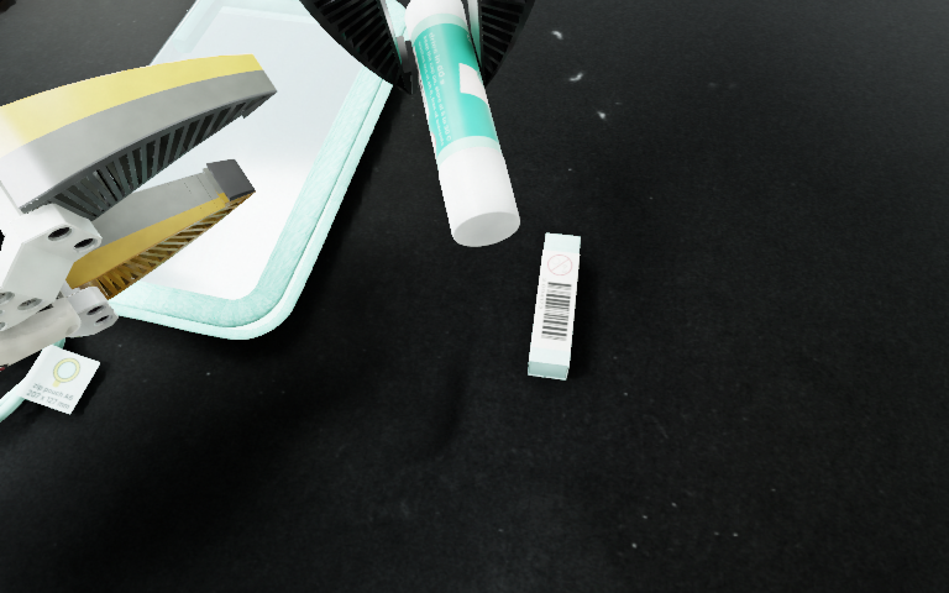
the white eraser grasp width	0.015 m
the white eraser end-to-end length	0.060 m
